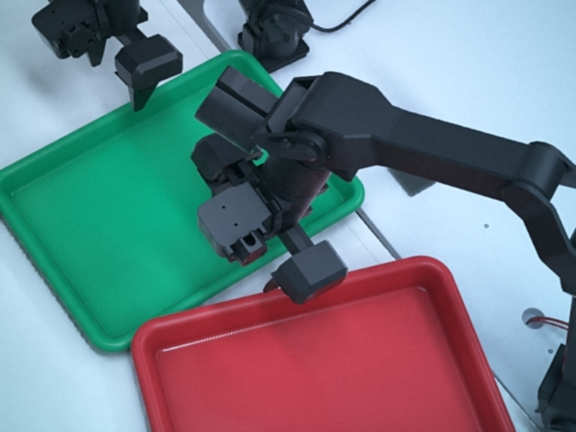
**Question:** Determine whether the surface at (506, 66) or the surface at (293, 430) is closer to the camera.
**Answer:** the surface at (293, 430)

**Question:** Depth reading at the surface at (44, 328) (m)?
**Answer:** 1.33 m

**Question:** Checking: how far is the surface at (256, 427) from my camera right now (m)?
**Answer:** 1.29 m

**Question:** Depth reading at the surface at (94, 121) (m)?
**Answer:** 1.44 m

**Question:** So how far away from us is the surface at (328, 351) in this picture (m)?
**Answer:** 1.33 m

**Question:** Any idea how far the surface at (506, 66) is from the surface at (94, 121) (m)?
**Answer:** 0.50 m

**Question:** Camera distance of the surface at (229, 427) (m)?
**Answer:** 1.29 m

